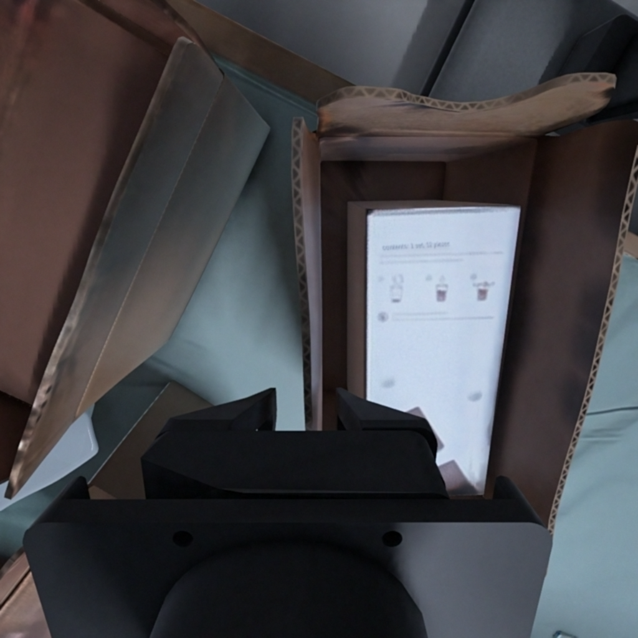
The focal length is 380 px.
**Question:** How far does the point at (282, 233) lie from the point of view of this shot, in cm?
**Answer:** 32.3 cm

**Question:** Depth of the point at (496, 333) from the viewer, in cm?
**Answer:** 19.5 cm

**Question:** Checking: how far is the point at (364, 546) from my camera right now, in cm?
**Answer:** 7.3 cm

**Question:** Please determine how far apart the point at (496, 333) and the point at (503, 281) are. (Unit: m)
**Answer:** 0.027 m

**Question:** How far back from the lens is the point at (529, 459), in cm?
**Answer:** 18.9 cm

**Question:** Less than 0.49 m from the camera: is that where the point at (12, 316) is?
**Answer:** yes

